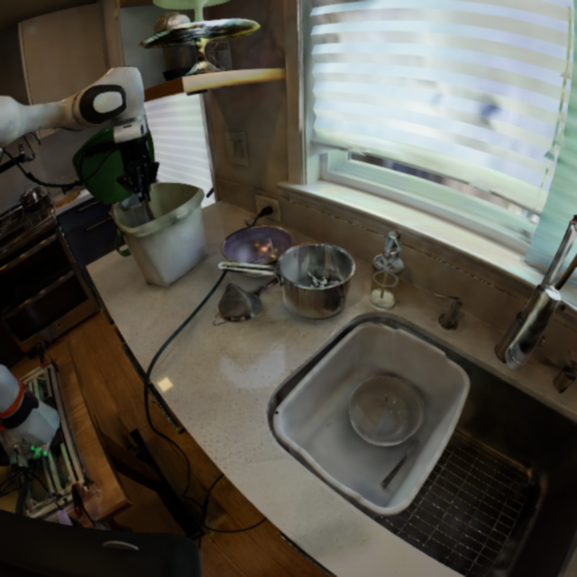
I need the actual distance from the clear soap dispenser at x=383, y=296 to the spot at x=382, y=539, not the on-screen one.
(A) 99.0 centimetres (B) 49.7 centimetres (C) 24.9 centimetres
B
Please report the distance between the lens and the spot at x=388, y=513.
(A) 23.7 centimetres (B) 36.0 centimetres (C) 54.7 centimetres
B
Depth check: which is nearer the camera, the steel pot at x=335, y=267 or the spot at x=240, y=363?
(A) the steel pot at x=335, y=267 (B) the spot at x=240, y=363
B
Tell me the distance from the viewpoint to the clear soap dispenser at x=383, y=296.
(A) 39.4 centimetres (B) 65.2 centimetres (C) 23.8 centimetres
B
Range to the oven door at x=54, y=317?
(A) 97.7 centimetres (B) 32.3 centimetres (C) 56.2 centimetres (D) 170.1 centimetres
D
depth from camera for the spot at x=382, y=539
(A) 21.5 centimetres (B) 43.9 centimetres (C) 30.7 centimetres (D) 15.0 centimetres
C
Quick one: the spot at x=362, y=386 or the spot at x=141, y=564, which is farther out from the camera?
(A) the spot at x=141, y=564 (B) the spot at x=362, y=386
B
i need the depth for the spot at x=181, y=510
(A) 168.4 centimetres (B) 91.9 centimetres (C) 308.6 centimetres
B
